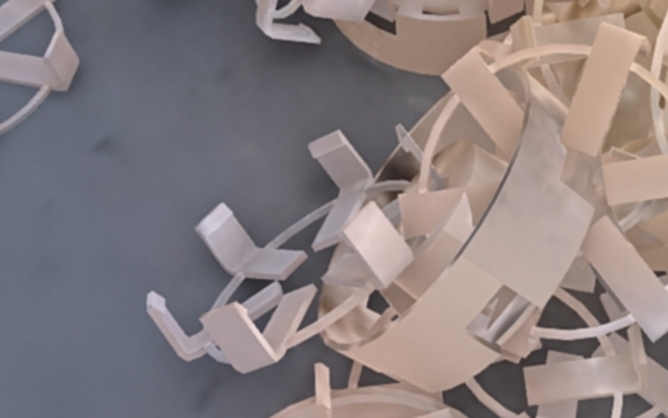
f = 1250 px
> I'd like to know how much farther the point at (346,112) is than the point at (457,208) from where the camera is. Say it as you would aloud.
seventy-one millimetres
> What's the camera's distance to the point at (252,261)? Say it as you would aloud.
two hundred eighty millimetres
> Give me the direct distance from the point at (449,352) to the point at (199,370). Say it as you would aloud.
seventy millimetres
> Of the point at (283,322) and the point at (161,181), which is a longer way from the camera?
the point at (161,181)
